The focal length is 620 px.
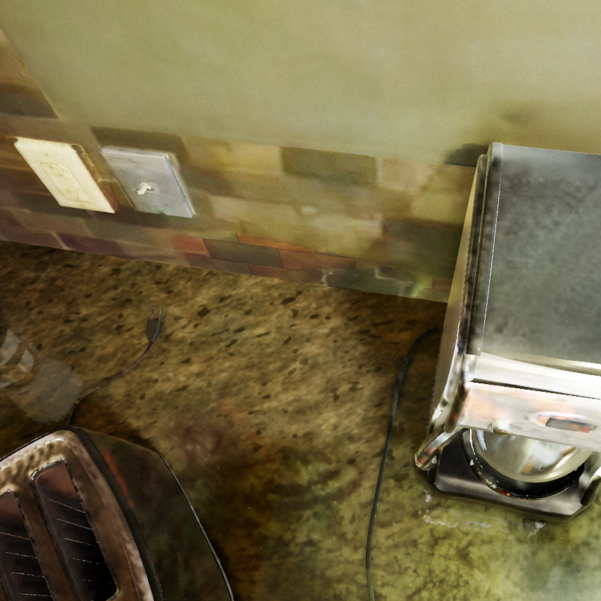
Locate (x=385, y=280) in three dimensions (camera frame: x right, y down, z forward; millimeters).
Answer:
(113, -27, 812)

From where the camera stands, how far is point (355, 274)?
32.18 inches

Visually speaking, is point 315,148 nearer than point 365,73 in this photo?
No

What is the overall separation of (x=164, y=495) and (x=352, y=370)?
0.885ft

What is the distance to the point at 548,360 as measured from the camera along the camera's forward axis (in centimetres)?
42.1

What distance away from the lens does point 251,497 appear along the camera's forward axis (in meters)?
0.750

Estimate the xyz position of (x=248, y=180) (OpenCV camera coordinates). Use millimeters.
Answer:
(-56, -131, 683)

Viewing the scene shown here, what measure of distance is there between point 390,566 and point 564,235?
43.3 centimetres

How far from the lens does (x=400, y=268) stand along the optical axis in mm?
776

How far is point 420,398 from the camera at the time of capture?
0.776 meters

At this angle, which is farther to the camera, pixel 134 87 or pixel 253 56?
pixel 134 87

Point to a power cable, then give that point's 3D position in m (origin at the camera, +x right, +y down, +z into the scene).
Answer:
(371, 592), at (0.078, 0.315, 0.682)

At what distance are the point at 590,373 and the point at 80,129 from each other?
551 millimetres

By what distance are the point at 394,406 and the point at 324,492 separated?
0.436 ft

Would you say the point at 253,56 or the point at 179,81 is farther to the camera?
the point at 179,81

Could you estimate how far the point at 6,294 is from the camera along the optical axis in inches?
36.38

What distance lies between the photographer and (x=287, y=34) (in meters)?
0.497

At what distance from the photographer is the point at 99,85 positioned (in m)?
0.610
